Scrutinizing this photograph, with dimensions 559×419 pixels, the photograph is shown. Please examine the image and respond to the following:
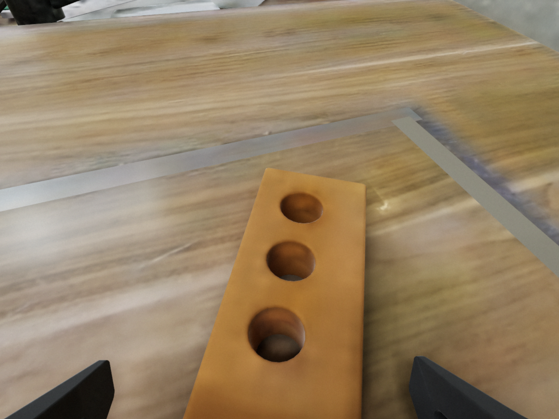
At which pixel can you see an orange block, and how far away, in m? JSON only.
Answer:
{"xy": [314, 226], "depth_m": 0.134}

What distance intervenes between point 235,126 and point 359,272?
15.0 centimetres

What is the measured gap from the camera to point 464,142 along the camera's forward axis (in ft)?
0.74

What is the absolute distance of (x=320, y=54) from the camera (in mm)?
309

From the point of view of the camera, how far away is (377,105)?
9.96 inches

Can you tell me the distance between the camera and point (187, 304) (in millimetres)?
141

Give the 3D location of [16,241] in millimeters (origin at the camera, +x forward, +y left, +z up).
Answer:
(158, 132, -16)

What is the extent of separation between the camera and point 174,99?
0.808 feet

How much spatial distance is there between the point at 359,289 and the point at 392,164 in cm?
11.8

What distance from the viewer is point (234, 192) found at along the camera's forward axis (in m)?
0.18

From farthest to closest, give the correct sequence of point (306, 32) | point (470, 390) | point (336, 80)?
point (306, 32)
point (336, 80)
point (470, 390)

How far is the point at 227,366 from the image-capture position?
97 millimetres

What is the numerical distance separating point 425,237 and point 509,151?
0.11m

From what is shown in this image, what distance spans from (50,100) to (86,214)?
0.423 feet

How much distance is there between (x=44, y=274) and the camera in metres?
0.15

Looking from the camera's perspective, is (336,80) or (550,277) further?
(336,80)

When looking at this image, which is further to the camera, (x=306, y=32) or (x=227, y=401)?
(x=306, y=32)

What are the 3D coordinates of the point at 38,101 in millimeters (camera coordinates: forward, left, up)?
(237, 181, 82)
